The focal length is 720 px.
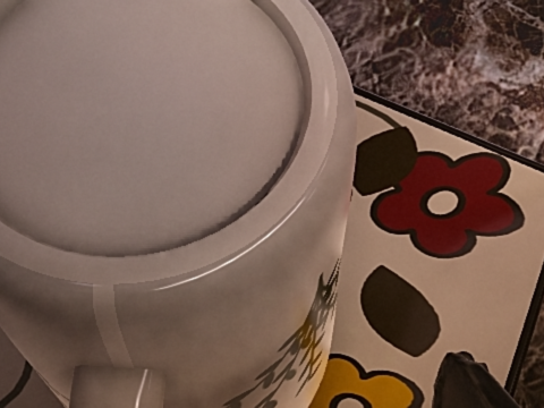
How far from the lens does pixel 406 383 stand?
23.3 centimetres

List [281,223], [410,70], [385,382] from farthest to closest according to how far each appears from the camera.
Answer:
[410,70] → [385,382] → [281,223]

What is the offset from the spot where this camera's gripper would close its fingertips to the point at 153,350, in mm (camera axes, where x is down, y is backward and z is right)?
(-5, 3, 0)

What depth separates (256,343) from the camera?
13.2 cm

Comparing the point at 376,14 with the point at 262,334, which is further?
the point at 376,14

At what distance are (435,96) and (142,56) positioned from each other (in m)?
0.189

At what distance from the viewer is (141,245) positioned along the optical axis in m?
0.106

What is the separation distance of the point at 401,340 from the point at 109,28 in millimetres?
155

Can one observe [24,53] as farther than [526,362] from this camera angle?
No

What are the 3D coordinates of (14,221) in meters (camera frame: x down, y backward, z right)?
(0.003, -0.107, -0.039)

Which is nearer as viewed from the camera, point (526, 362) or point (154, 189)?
point (154, 189)

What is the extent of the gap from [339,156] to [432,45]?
0.202 m

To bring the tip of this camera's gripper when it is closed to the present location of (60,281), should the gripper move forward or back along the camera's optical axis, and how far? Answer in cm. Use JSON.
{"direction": "back", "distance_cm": 1.7}

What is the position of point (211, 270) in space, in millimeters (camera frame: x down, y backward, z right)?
(9, -102, -9)

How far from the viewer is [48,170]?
11.1cm

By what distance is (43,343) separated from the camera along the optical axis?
120mm

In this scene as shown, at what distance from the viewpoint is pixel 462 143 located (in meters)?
0.258

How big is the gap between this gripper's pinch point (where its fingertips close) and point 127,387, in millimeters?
7

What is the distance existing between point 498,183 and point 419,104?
4.8cm

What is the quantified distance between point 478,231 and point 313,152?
0.158 meters

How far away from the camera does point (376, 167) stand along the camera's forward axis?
0.262 m

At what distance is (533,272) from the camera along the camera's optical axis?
0.240 meters

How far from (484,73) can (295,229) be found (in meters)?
0.211

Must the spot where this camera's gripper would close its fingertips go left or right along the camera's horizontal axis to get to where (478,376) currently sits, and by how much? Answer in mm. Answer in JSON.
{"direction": "right", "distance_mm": 49}

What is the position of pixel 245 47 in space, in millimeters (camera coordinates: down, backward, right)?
(-27, -122, -5)

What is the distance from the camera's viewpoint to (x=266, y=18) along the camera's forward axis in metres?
0.125

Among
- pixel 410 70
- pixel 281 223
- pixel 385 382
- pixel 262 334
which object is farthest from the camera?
pixel 410 70
